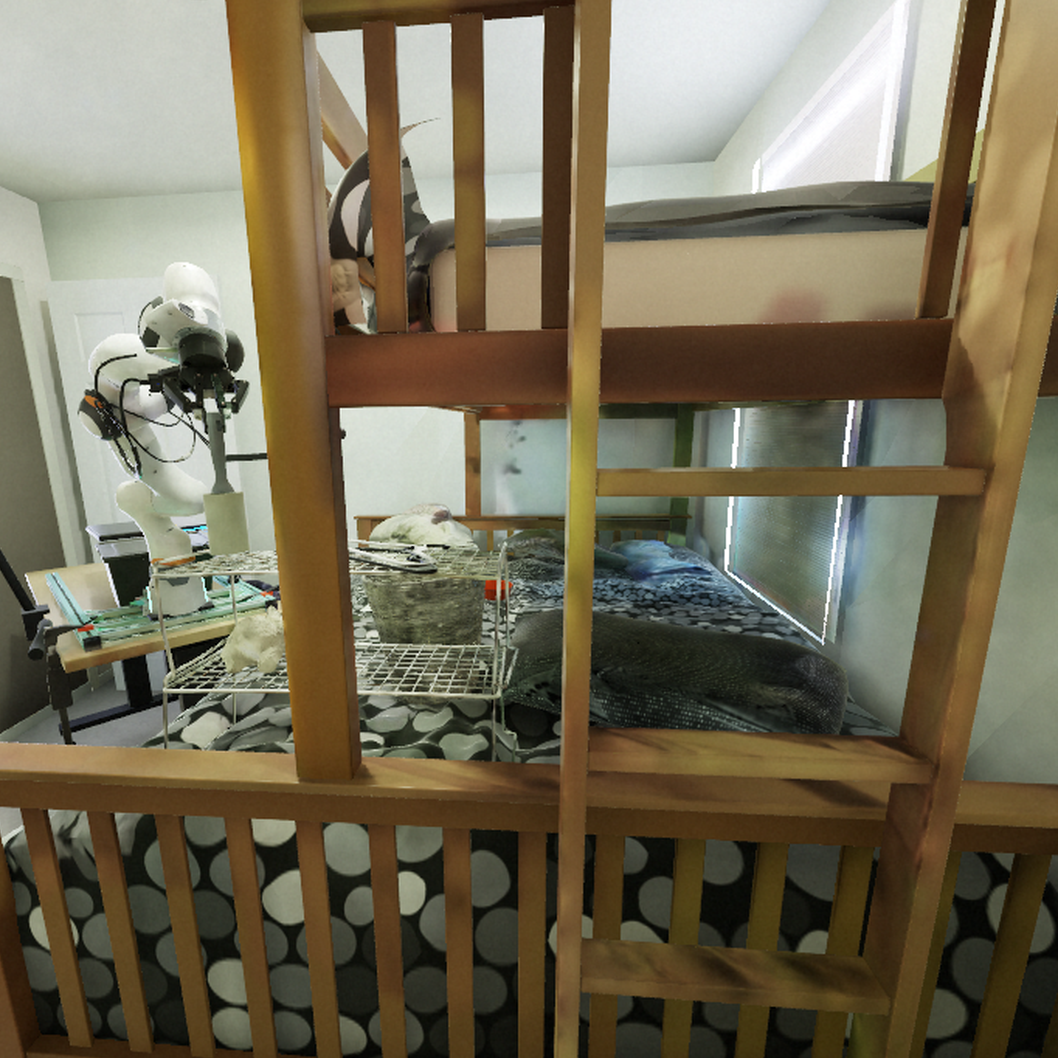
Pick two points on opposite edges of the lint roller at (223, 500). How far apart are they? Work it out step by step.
Actual size ≈ 23.3 cm
Endpoints: (212, 411), (230, 553)
Apparent size = √((230 - 212)² + (553 - 411)²) = 143 px
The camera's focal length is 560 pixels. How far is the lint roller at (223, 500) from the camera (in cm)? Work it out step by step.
Distance from the camera = focal length · actual size / apparent size = 560 · 23.3 / 143 = 91.2 cm
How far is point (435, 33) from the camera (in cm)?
159.2
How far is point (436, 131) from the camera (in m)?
2.12
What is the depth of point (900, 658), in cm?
124.1
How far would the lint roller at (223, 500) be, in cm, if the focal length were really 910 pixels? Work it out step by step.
Distance from the camera = focal length · actual size / apparent size = 910 · 23.3 / 143 = 148.3 cm
